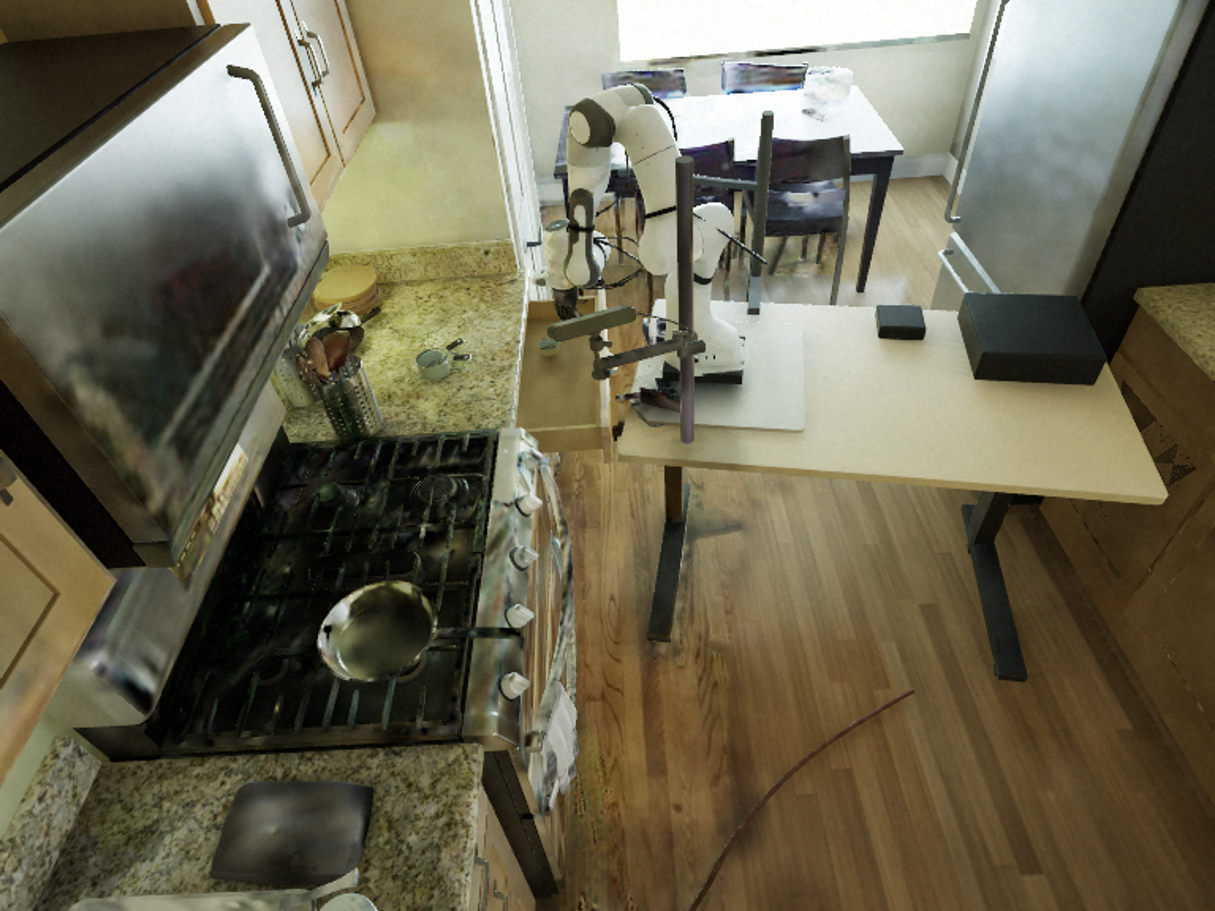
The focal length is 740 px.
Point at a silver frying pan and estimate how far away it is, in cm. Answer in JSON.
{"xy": [402, 623], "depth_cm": 136.9}
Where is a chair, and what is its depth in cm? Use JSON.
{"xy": [796, 181], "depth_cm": 317.1}
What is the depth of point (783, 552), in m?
2.601
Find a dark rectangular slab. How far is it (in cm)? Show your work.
Position in the image: (314, 827)
Opposite edges: (221, 833), (366, 833)
Apparent span = 366 − 221 = 145 px
True span ≈ 22.2 cm
Depth = focal length × true span ÷ apparent span = 740 × 22.2 ÷ 145 = 113.3 cm
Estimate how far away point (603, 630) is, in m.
2.428
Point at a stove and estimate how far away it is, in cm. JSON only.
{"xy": [174, 740], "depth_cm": 124.9}
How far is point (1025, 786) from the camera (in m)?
1.987
